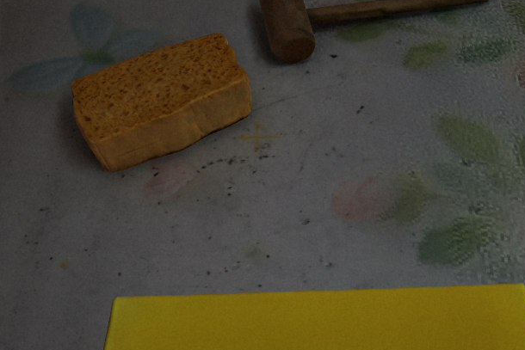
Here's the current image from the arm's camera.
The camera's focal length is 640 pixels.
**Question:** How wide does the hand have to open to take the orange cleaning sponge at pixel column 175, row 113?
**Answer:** 7.4 centimeters

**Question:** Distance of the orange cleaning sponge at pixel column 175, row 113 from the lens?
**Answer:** 40.4 centimeters

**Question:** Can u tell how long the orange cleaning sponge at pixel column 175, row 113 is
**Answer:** 11.1 centimeters

